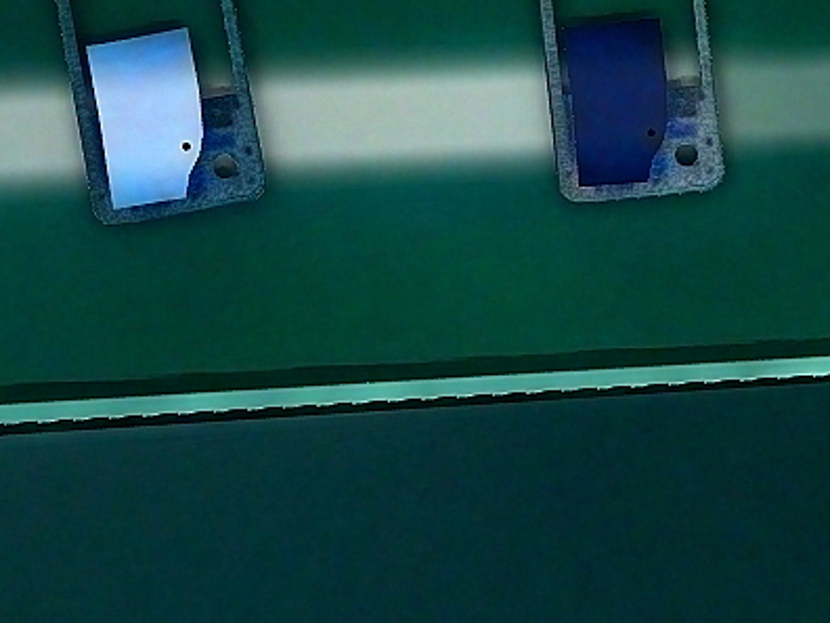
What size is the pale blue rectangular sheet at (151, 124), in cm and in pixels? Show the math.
True size ~ 7.4 cm
Edges: (137, 38), (164, 201)
Apparent size = sqrt((164 - 137)**2 + (201 - 38)**2) = 165 px
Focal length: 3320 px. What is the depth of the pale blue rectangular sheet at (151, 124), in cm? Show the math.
Depth = focal length * true size / apparent size = 3320 * 7.4 / 165 = 148.9 cm
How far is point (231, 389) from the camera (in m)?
1.475
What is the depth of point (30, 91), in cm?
147.8
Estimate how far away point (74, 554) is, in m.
1.435
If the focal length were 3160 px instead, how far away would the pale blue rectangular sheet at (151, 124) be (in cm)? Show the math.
Depth = focal length * true size / apparent size = 3160 * 7.4 / 165 = 141.7 cm
